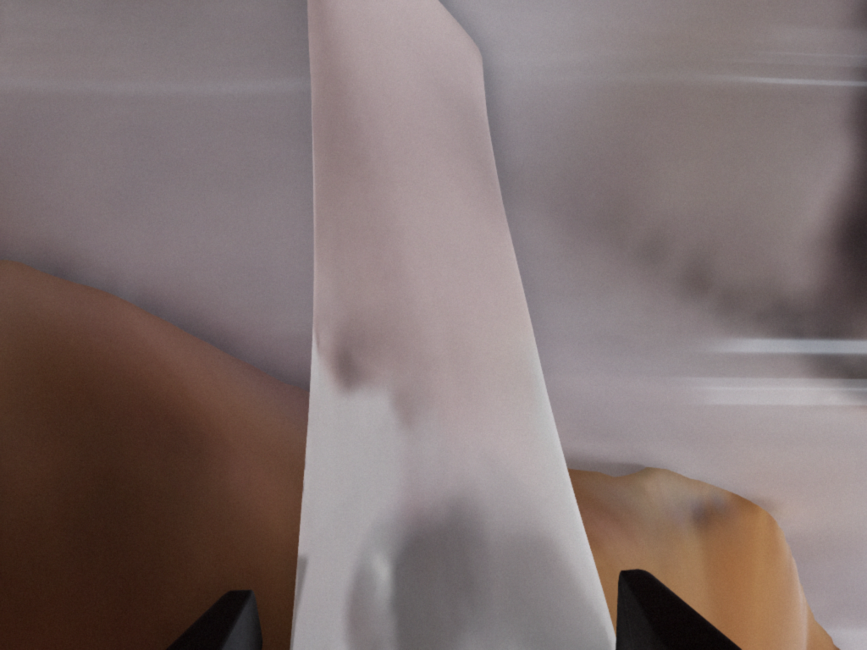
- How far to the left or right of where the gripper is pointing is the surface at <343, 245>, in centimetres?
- Left 1.1 cm.
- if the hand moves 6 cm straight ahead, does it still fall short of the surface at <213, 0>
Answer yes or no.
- Yes.
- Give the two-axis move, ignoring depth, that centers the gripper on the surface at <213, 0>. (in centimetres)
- Left 3.7 cm, then up 5.5 cm.
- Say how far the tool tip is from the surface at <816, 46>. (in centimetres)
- About 12.1 cm.
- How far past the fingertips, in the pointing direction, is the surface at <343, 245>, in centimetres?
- About 2.6 cm.
